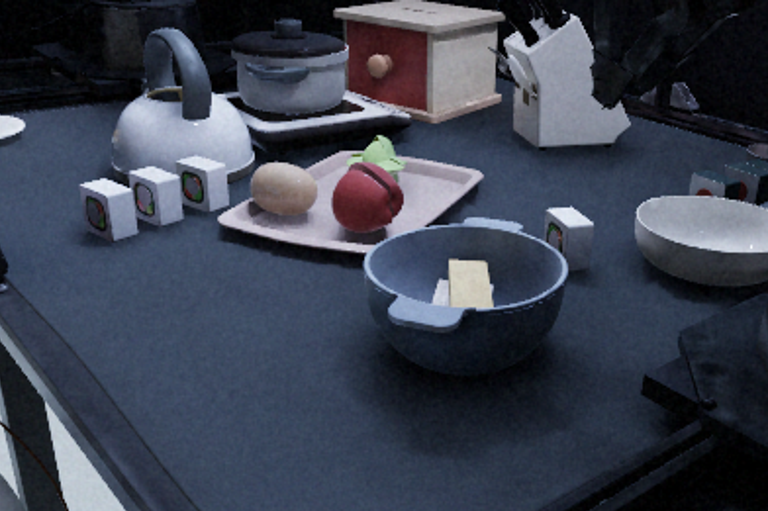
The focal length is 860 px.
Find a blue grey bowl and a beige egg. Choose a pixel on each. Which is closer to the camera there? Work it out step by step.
Blue grey bowl: pixel (486, 345), depth ≈ 45.7 cm
Beige egg: pixel (296, 188), depth ≈ 66.3 cm
Compare the depths: 45.7 < 66.3
Closer to the camera: blue grey bowl
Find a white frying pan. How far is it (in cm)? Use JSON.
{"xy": [700, 232], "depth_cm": 68.5}
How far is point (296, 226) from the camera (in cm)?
67.0
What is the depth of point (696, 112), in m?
1.00
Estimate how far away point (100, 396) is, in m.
0.45
